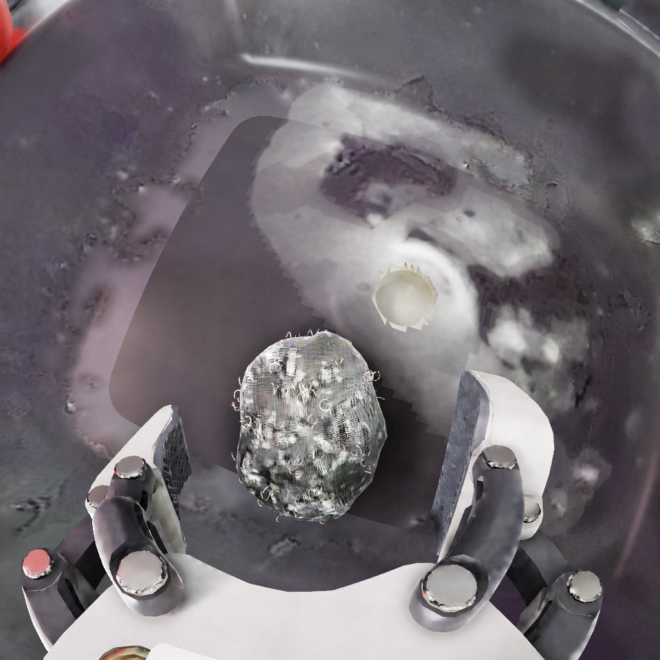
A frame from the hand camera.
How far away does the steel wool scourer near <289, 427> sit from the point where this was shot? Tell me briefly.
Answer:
About 3.9 in.
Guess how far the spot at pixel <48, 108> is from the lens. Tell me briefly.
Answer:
It's roughly 4.2 in from the lens.
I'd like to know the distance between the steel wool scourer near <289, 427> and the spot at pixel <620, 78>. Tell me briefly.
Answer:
They're about 9.5 in apart.
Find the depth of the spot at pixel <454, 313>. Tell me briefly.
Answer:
About 5.8 in from the camera.
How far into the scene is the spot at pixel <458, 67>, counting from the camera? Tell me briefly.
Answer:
It's 5.6 in away.
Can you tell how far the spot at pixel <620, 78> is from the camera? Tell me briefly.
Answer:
Roughly 4.0 in.
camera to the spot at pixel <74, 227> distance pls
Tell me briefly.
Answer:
5.5 in from the camera.
